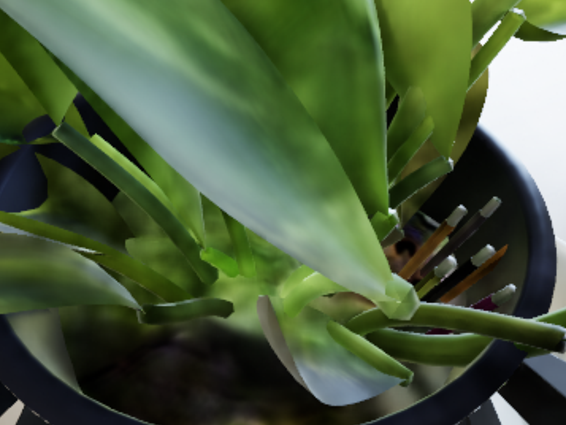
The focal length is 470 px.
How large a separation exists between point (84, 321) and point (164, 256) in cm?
1.9

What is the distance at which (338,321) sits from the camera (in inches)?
3.49

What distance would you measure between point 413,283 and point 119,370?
0.189ft

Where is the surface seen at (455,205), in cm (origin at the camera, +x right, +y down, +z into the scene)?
(3.8, -0.2, 10.0)

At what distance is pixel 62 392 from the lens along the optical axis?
2.13 inches

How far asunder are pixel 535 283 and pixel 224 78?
0.052 m

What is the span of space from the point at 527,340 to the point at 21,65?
0.226ft

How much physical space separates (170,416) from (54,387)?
1.08 inches

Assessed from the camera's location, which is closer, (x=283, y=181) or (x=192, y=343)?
(x=283, y=181)

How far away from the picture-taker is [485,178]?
0.297ft

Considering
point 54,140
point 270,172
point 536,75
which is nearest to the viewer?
point 270,172

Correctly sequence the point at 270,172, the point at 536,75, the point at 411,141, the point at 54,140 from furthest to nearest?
the point at 536,75
the point at 54,140
the point at 411,141
the point at 270,172

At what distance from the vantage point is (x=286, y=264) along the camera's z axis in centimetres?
9.8

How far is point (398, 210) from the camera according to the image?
86mm

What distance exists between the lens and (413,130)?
0.069 meters

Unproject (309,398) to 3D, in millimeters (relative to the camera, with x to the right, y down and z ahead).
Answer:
(5, 31, 79)

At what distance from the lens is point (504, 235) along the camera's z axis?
8.2cm

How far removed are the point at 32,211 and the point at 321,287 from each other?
57mm

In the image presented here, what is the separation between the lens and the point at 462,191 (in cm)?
9.8

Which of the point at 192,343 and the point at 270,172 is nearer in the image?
the point at 270,172

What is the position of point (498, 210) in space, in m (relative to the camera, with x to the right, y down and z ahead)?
(0.040, 0.000, 0.086)

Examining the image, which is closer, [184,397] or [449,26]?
[449,26]

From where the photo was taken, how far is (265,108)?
48 mm
